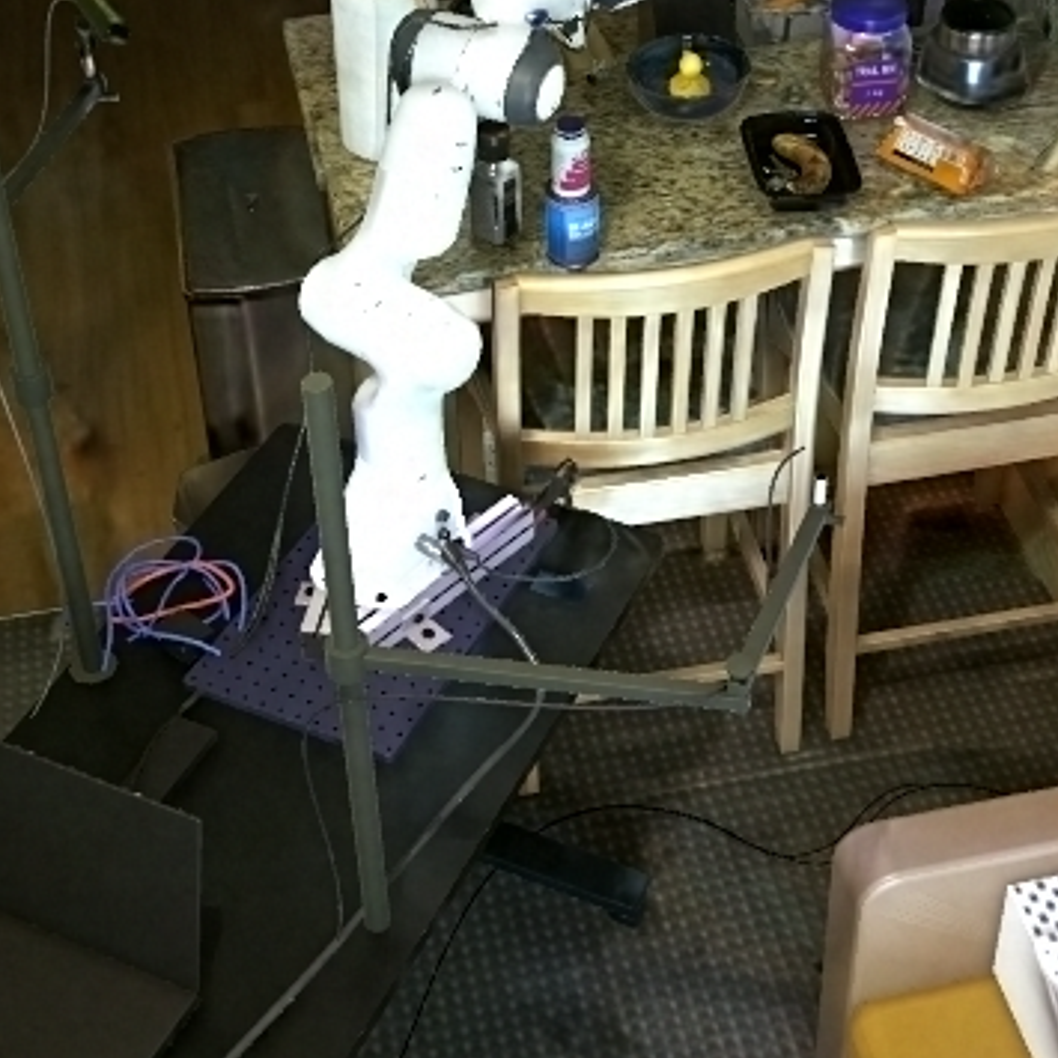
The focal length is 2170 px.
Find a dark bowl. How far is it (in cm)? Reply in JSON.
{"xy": [654, 87], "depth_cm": 336.5}
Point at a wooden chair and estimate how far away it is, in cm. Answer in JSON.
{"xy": [1011, 371], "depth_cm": 335.1}
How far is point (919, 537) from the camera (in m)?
3.969
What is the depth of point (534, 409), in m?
3.286
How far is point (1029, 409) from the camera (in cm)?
332.1
